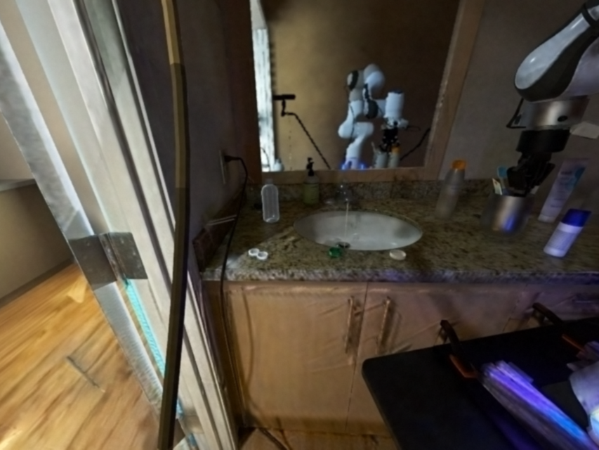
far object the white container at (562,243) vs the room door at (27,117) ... the white container
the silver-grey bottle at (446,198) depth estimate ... 79.5 cm
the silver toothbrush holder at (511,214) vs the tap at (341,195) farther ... the tap
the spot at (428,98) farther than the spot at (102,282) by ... 46.4 cm
